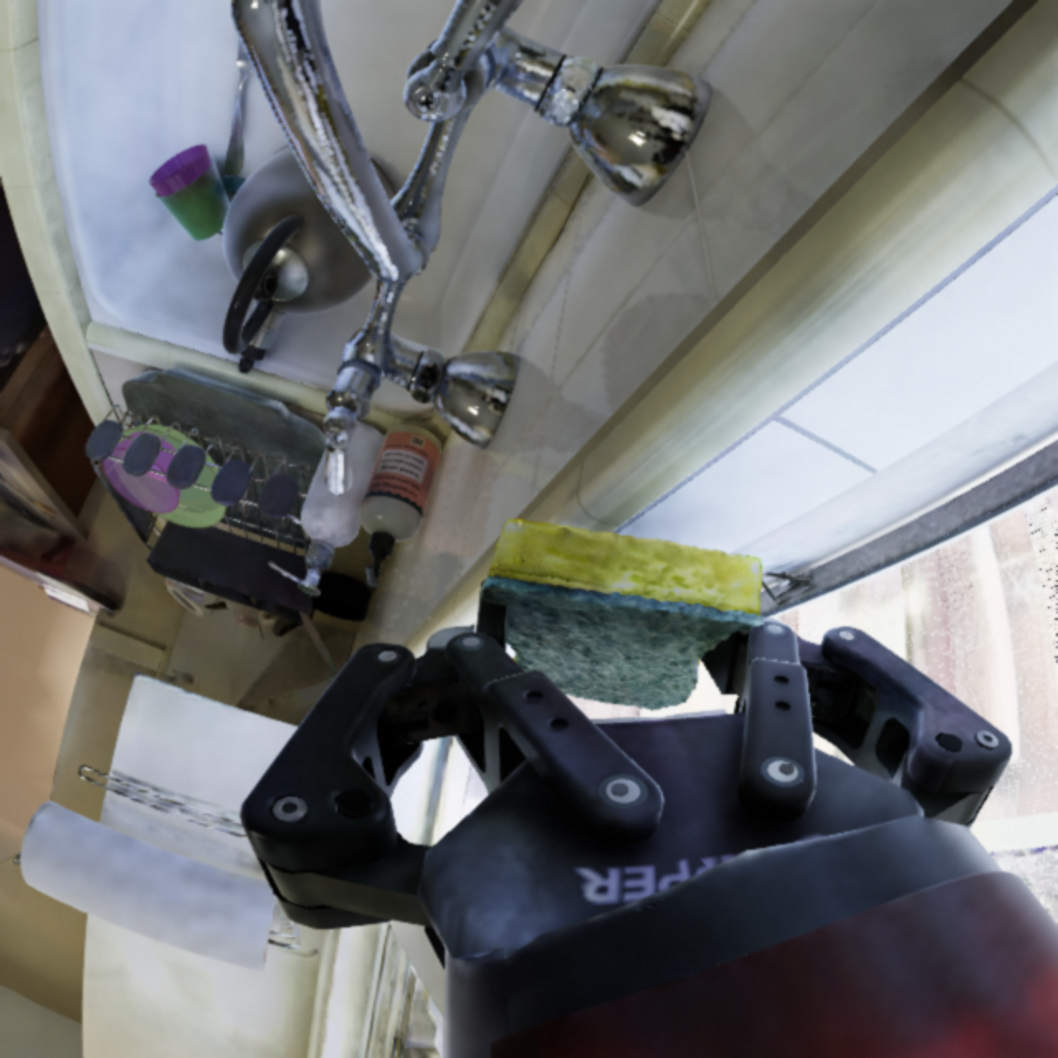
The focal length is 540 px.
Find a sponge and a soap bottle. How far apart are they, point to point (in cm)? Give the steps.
Sponge: pixel (602, 637), depth ≈ 15.0 cm
Soap bottle: pixel (397, 457), depth ≈ 56.9 cm
Offset across the image ≈ 19.6 cm
Depth offset = 56.9 − 15.0 = 41.9 cm
Distance = √(offset across the image² + depth offset²) = √(19.6² + 41.9²) = 46.3 cm
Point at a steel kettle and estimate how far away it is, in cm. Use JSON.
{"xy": [276, 184], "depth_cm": 40.0}
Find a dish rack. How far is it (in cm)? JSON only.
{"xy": [247, 427], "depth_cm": 60.8}
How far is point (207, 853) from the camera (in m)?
0.501
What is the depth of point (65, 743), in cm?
107.4
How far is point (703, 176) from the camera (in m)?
0.139
